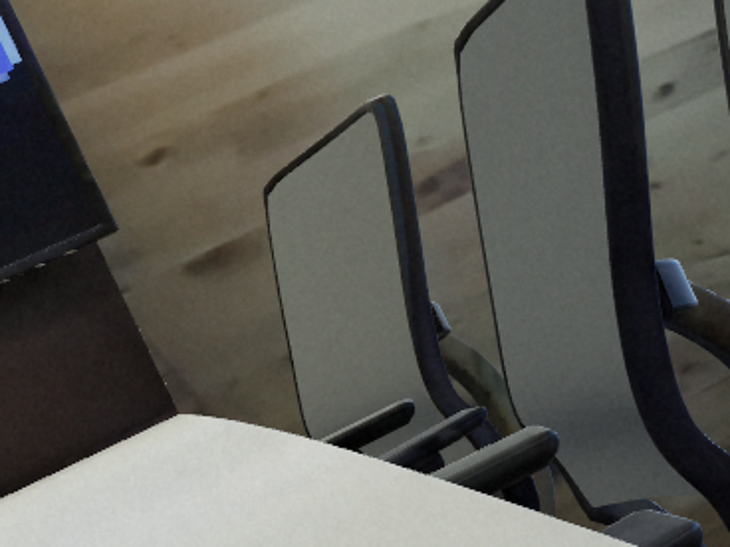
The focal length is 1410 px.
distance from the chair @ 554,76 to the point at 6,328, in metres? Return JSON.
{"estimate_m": 1.18}

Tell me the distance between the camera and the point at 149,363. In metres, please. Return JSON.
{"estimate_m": 2.16}

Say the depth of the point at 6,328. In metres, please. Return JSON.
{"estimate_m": 2.12}

